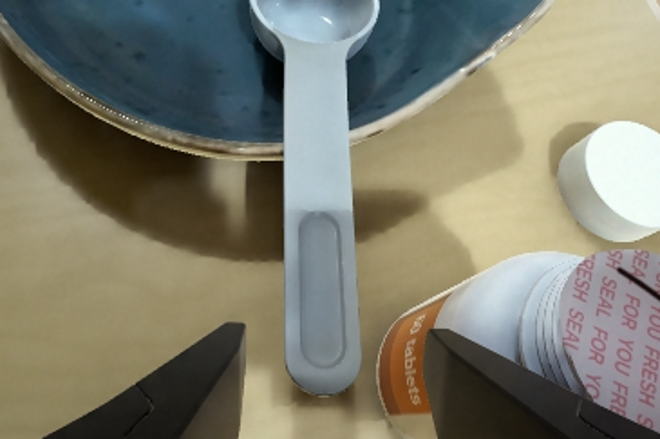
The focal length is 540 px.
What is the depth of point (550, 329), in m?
0.10
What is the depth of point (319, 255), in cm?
14.1
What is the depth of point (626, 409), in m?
0.09
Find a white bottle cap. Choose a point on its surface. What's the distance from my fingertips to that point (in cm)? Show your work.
Where the fingertips would meet: pixel (334, 351), depth ≈ 10.9 cm
White bottle cap: pixel (617, 197), depth ≈ 19.4 cm
Forward = object depth − fingertip depth = 19.4 − 10.9 = 8.5 cm
Right of the fingertips ≈ 10.9 cm
Down from the fingertips ≈ -3.5 cm
Total distance = √(forward² + right² + down²) = √(8.5² + 10.9² + (-3.5)²) = 14.3 cm
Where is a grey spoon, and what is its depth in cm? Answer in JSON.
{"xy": [322, 322], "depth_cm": 13.4}
